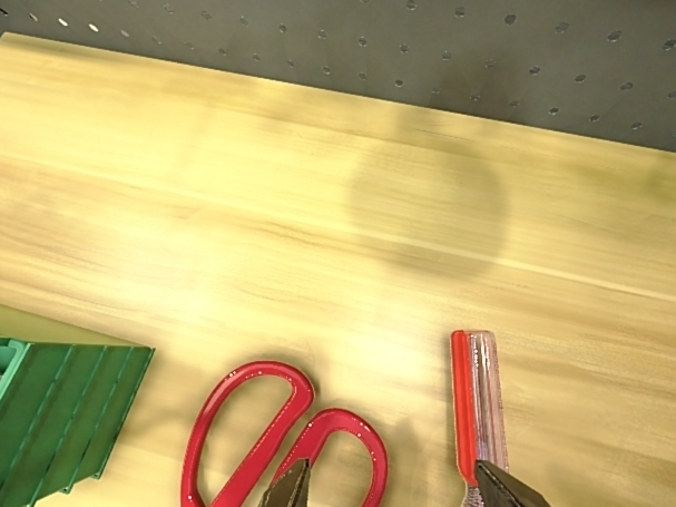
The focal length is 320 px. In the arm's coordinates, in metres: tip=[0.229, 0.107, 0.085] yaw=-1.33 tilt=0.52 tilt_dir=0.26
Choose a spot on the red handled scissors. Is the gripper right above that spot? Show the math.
Red handled scissors: pixel (229, 494)
Where the gripper would land: (376, 413)
Offset right in the picture ≈ -0.069 m
Offset up in the picture ≈ -0.033 m
Picture right, in the arm's axes = (cos(yaw), sin(yaw)) = (cos(-1.33), sin(-1.33)) = (0.238, -0.971)
Picture up, in the arm's axes = (-sin(yaw), cos(yaw)) = (0.971, 0.238)
Move = offset right × picture right + offset up × picture up = -0.069 × (0.238, -0.971) + (-0.033) × (0.971, 0.238) = (-0.048, 0.059) m
New position = tip + move = (0.229, 0.107) + (-0.048, 0.059) = (0.181, 0.166) m
Length of the move = √((-0.048)² + 0.059²) = 0.076 m
Lined up (within 0.02 m)? 0.076 ≥ 0.02, so no
